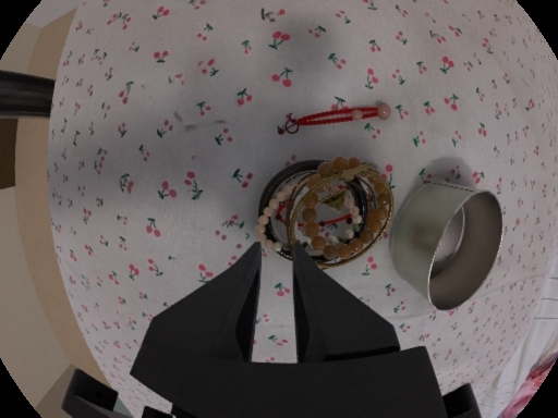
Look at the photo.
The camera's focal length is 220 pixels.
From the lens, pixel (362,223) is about 15 cm away.
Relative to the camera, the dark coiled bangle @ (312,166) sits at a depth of 14 cm.
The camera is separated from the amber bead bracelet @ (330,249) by 14 cm.
